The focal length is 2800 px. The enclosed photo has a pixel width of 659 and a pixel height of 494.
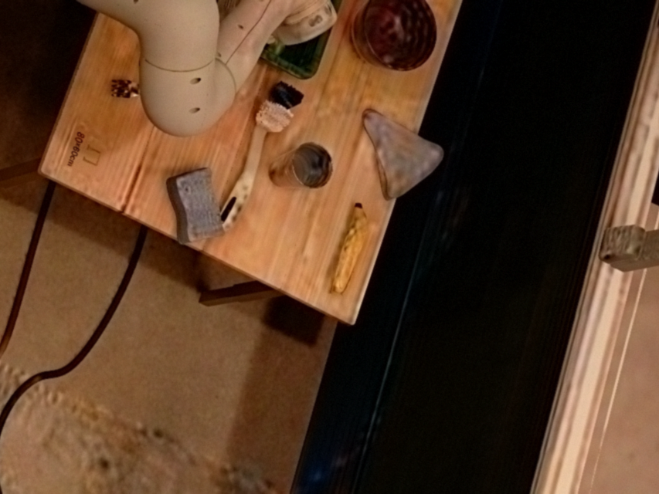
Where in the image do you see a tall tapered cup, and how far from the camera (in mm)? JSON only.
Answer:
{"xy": [318, 167], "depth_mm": 4435}

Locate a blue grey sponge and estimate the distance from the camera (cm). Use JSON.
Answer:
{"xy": [196, 224], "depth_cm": 435.0}

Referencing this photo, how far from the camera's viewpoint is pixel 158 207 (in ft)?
14.313

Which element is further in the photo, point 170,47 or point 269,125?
point 269,125

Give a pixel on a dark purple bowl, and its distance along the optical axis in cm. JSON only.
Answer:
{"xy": [386, 48], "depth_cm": 459.3}

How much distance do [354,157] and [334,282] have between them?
21.2 cm

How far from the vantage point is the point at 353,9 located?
4.581 meters

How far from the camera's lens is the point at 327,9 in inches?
158.59

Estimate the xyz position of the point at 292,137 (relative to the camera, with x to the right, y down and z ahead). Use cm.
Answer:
(-6.0, -17.6, 449.8)

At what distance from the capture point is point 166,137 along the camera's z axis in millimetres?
4382

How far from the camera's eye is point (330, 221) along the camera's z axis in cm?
451.9

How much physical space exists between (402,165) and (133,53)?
1.671ft

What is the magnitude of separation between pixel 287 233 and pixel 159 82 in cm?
82.4

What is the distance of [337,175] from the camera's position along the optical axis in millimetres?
4535

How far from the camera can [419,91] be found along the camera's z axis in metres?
4.630

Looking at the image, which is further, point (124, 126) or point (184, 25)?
point (124, 126)

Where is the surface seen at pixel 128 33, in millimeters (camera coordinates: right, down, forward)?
(-314, -333, 4366)

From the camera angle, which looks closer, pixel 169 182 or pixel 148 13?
pixel 148 13

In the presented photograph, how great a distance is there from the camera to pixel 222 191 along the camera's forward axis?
4.423 m

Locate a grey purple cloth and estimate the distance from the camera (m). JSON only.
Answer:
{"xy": [399, 154], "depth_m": 4.587}

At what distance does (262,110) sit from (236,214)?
174mm
